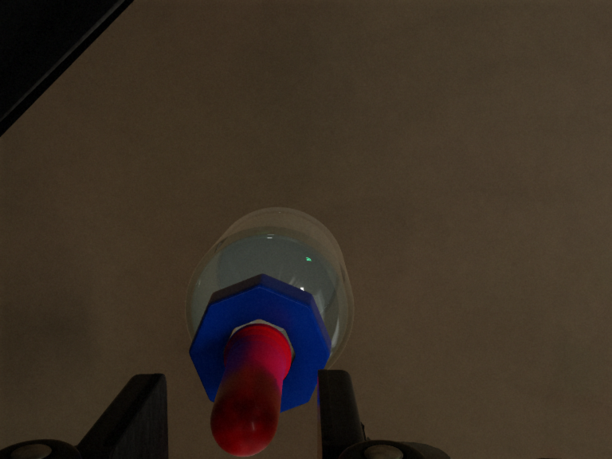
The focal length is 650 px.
### Compare pixel (x=609, y=455) with the dropper at (x=256, y=423): which one is closer to the camera?
The dropper at (x=256, y=423).

### How far away does pixel (x=403, y=398) sit from the point where this was shot?
11.0 inches.

### i need the depth for pixel (x=366, y=416)
11.1 inches.

### How far would I have to move to get from pixel (x=550, y=225) to the dropper at (x=256, y=423) in a straight line?
7.2 inches.

### Can you tell if pixel (x=611, y=205) is more than 5 inches away from the camera?
Yep.

